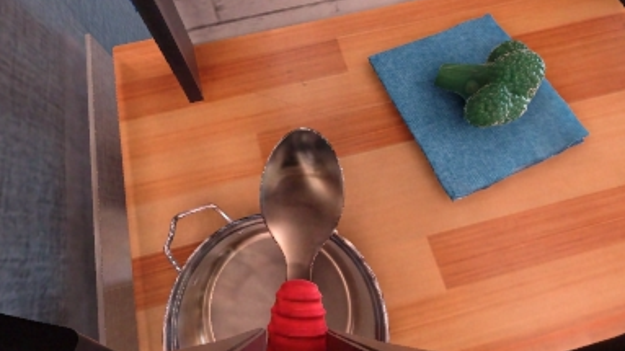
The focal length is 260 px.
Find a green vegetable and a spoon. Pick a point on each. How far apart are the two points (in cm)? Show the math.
Green vegetable: at (511, 80), depth: about 13.6 cm
Spoon: at (297, 173), depth: about 10.1 cm
Gap in the image plane: about 12.6 cm
Depth gap = 13.6 - 10.1 = 3.5 cm
Distance = sqrt(gap in the image plane^2 + depth gap^2) = sqrt(12.6^2 + 3.5^2) = 13.1 cm
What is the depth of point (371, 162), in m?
0.163
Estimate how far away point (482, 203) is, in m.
0.156
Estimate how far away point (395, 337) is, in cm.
13.8
